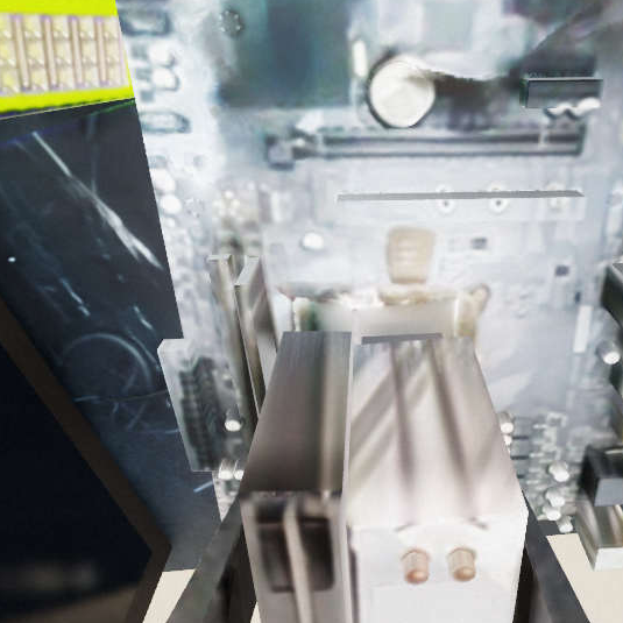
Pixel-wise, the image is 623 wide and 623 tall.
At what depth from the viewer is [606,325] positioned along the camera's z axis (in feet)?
0.734

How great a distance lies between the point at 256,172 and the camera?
0.697 feet

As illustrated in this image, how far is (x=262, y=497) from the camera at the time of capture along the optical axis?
13.5 centimetres

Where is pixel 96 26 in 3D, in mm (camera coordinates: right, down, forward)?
(-117, -160, 352)

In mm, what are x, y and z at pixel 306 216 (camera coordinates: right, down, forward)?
(0, -35, 217)

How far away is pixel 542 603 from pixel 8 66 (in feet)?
1.131

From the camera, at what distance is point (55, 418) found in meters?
0.502

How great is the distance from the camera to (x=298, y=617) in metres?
0.148

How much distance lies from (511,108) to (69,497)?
0.455 meters

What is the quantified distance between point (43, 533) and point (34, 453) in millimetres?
61

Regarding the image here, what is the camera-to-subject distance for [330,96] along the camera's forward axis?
0.199 meters

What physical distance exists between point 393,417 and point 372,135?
10.1 cm

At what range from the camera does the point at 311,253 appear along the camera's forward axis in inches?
8.80

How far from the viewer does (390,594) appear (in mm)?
134
